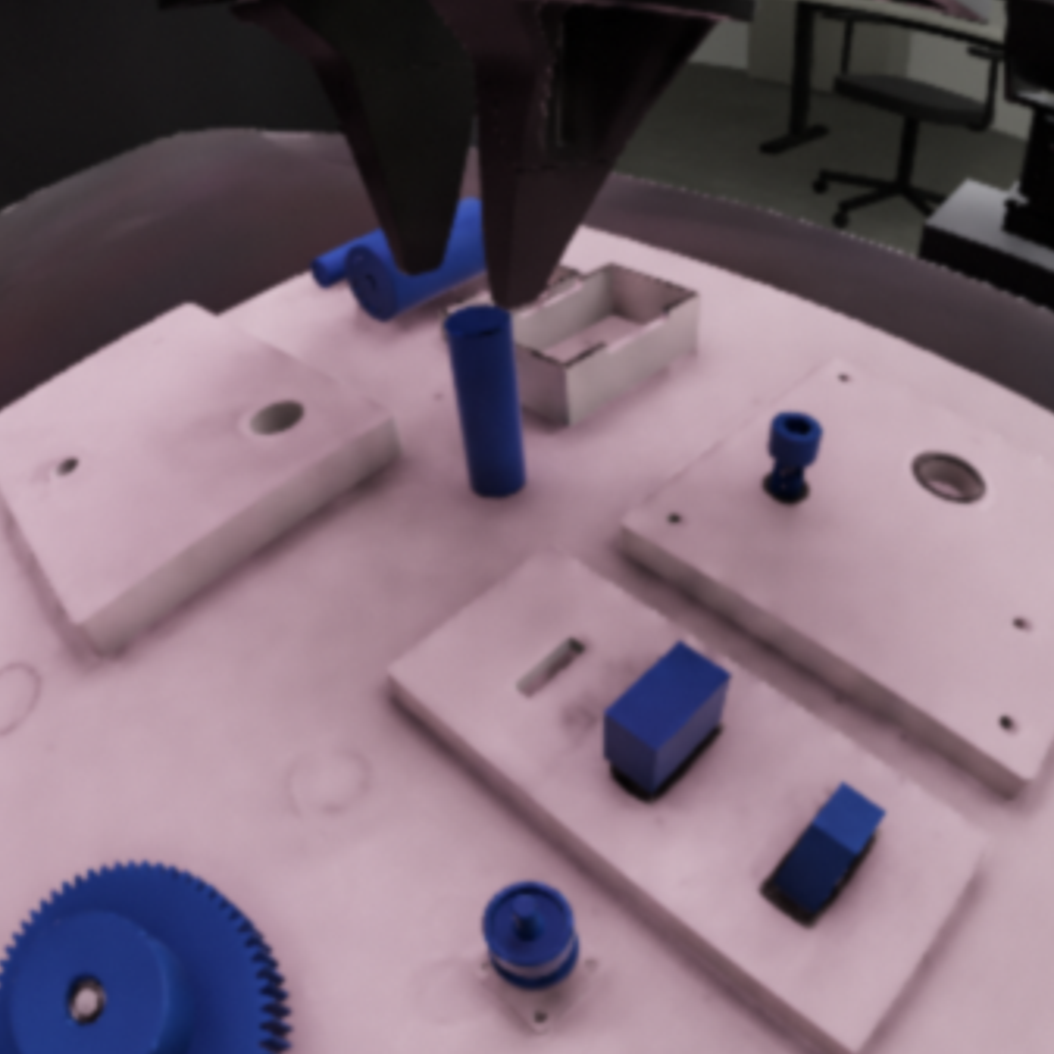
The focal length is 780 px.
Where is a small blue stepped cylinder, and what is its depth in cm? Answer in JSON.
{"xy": [523, 927], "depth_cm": 10.2}
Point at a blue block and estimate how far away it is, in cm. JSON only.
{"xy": [655, 736], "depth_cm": 12.5}
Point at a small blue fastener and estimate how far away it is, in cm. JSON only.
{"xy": [792, 442], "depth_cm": 17.0}
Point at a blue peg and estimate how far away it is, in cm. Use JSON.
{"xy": [489, 336], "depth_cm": 16.7}
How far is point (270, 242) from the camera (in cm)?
37.3
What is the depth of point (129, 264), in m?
0.39
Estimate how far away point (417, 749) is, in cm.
15.7
